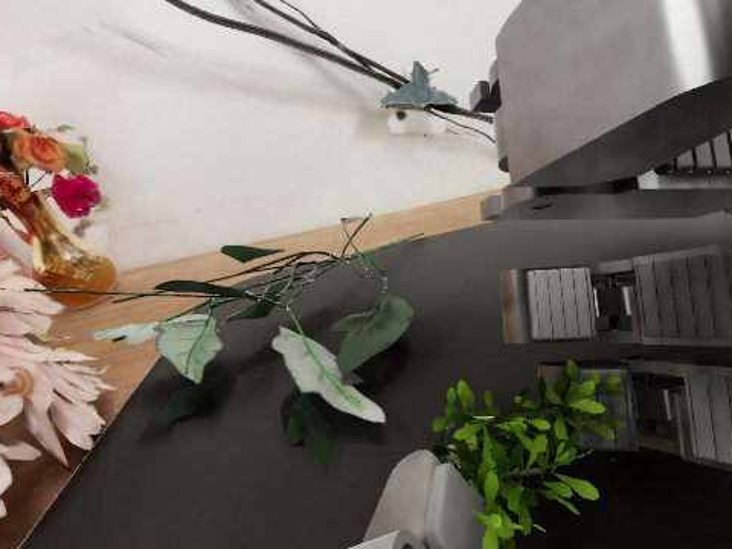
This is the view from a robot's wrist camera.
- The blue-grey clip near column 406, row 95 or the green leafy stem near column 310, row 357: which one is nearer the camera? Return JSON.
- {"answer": "green leafy stem"}
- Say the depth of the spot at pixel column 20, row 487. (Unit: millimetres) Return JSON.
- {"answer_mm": 199}
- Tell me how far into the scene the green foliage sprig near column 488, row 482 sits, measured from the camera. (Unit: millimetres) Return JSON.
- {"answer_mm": 75}
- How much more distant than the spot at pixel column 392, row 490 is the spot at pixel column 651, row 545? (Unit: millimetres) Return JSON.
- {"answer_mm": 21}
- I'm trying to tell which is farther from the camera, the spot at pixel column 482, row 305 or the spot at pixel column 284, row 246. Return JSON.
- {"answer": "spot at pixel column 284, row 246"}
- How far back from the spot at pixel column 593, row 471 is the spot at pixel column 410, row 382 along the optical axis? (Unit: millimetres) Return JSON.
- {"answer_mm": 63}
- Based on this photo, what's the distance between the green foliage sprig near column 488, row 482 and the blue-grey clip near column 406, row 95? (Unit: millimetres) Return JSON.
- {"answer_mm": 374}
